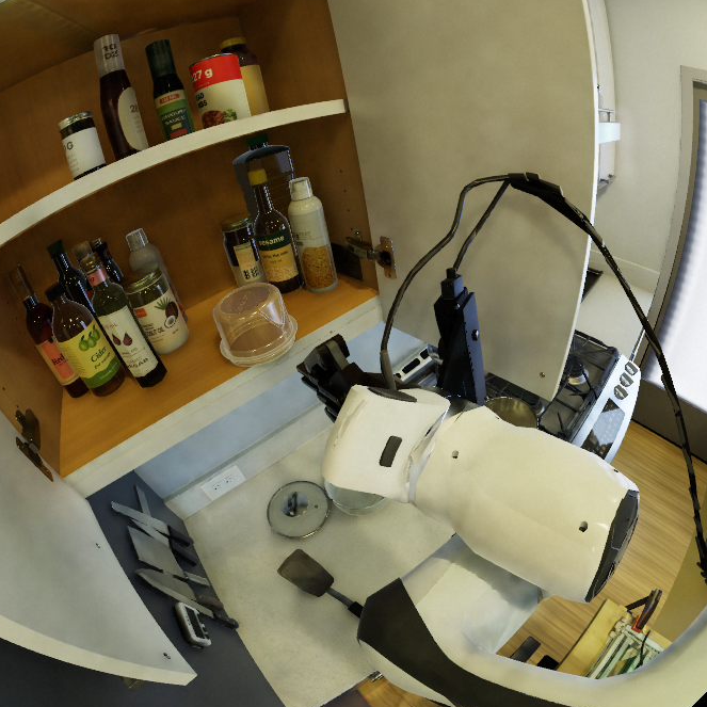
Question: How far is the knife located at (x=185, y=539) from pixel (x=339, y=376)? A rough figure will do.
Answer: My estimate is 72 centimetres.

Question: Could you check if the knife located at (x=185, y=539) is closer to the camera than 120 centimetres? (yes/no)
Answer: yes

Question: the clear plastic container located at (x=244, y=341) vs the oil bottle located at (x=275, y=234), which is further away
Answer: The farther one is the oil bottle.

